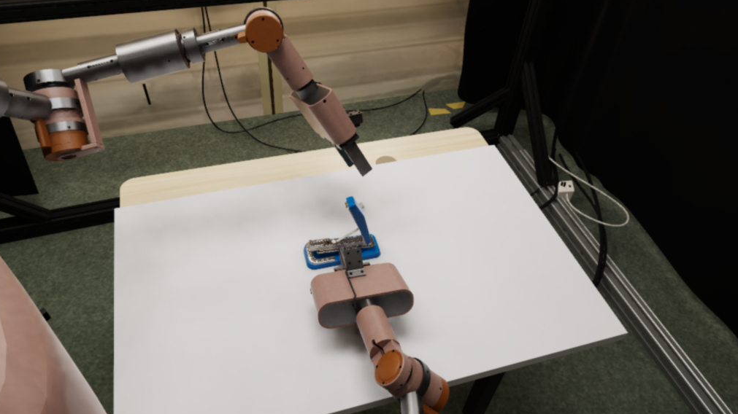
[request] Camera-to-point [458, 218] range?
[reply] 1.1 m.
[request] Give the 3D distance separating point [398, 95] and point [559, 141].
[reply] 0.7 m.
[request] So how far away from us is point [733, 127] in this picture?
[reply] 1.5 m.
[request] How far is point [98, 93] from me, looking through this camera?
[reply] 2.0 m.
